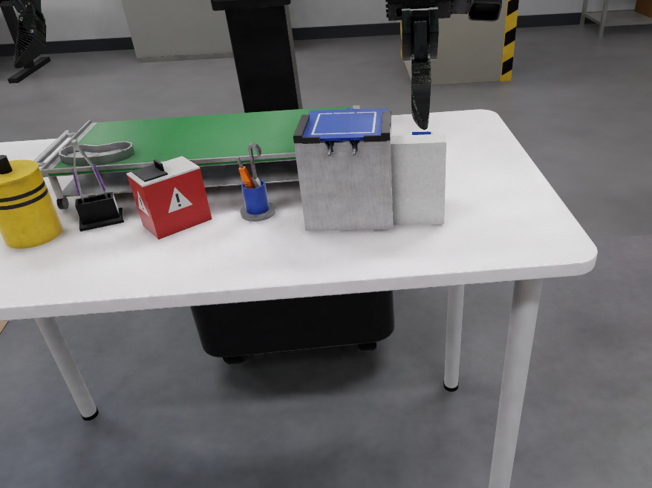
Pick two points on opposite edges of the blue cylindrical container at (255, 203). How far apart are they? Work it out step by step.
Actual size: about 5.1 cm
Edges: (253, 188), (259, 220)
Size in pixels = sqrt((259 - 253)^2 + (220 - 188)^2) = 33 px
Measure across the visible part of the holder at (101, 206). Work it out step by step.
Actual size: about 5.3 cm
Edges: (96, 195), (102, 226)
Size in pixels = sqrt((102 - 96)^2 + (226 - 195)^2) = 32 px
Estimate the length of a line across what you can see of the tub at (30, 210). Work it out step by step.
Actual size: about 10.2 cm
Edges: (12, 183), (37, 246)
Size in pixels = sqrt((37 - 12)^2 + (246 - 183)^2) = 68 px
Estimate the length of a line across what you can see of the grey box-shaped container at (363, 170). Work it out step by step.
Actual size: about 20.9 cm
Edges: (297, 173), (445, 168)
Size in pixels = sqrt((445 - 297)^2 + (173 - 168)^2) = 148 px
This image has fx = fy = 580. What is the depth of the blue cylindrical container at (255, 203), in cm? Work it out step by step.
Depth = focal length * actual size / size in pixels = 580 * 5.1 / 33 = 89.6 cm
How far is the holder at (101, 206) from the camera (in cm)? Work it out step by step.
Depth = focal length * actual size / size in pixels = 580 * 5.3 / 32 = 96.1 cm
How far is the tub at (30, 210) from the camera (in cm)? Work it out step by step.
Depth = focal length * actual size / size in pixels = 580 * 10.2 / 68 = 87.0 cm
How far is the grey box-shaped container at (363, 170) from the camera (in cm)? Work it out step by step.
Depth = focal length * actual size / size in pixels = 580 * 20.9 / 148 = 81.9 cm
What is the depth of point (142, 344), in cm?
190.3
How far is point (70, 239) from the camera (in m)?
0.890
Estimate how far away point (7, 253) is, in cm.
86.4
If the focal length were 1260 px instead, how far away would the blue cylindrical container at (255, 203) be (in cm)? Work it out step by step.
Depth = focal length * actual size / size in pixels = 1260 * 5.1 / 33 = 194.7 cm
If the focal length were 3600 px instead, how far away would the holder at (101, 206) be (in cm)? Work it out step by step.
Depth = focal length * actual size / size in pixels = 3600 * 5.3 / 32 = 596.2 cm
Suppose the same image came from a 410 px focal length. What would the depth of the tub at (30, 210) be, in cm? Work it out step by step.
Depth = focal length * actual size / size in pixels = 410 * 10.2 / 68 = 61.5 cm
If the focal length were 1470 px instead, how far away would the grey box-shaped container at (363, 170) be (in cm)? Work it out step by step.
Depth = focal length * actual size / size in pixels = 1470 * 20.9 / 148 = 207.6 cm
